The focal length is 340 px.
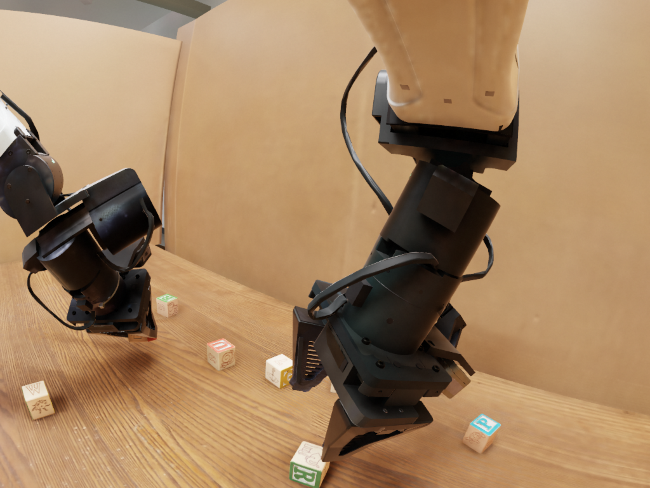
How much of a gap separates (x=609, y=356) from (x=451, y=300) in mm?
277

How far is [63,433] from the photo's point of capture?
24.2 centimetres

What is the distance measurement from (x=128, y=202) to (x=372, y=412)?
25.9 centimetres

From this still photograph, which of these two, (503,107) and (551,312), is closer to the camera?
(503,107)

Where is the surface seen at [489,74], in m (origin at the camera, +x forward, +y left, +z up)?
(0.090, -0.053, 0.054)

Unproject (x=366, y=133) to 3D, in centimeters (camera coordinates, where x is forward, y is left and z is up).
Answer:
(54.5, -7.0, 18.5)

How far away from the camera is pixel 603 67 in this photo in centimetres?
31.5

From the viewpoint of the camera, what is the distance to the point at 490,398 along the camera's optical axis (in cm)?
40.6

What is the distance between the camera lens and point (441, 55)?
8.2cm

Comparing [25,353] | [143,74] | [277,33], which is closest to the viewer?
[25,353]

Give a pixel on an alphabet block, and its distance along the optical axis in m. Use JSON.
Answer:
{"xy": [222, 348], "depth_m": 0.429}

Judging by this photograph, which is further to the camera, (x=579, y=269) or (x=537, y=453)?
(x=579, y=269)

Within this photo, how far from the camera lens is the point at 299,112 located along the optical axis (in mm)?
622

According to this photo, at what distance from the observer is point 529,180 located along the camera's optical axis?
410 mm

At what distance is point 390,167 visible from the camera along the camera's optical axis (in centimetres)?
52.9

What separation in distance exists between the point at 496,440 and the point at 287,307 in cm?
45.4

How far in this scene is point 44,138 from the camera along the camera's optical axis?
653 millimetres

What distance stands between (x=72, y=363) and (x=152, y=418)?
0.554 ft
